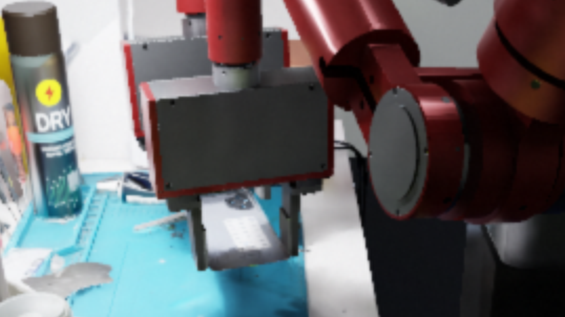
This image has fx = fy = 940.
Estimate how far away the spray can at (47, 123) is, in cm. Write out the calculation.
Real span ≈ 17.7 cm
Edges: (36, 56), (63, 220)
Span in pixels = √((63 − 36)² + (220 − 56)²) = 166 px
Depth = focal length × real span ÷ span in pixels = 940 × 17.7 ÷ 166 = 100.2 cm
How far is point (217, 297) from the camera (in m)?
0.875
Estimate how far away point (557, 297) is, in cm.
85.2
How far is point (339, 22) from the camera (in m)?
0.571
